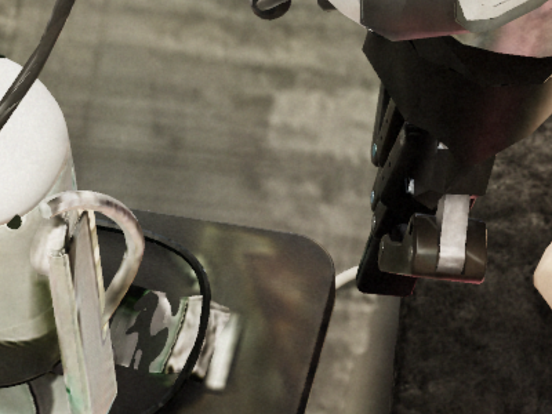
I want to know how far point column 485, row 398 is from the camera. Give it in metres.
Answer: 1.63 metres
what's the real distance point column 485, row 398 to point column 7, row 348
Give it in metres.
Answer: 0.26 metres
How long would a straight line from point column 482, row 178 to point column 538, row 57 be, in metres?
Answer: 0.07 metres
Looking at this photo, what's the depth of point column 6, row 146, in metres?
Answer: 1.42 metres
